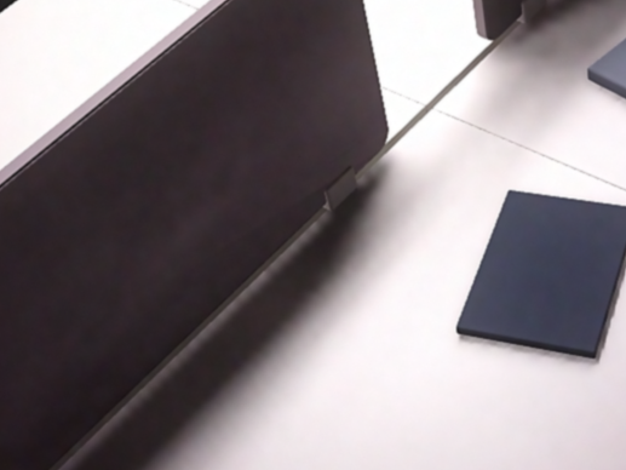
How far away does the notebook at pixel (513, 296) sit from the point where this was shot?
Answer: 142 cm.
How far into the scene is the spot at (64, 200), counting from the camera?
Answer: 124 cm.
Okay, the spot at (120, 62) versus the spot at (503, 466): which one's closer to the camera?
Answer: The spot at (503, 466).
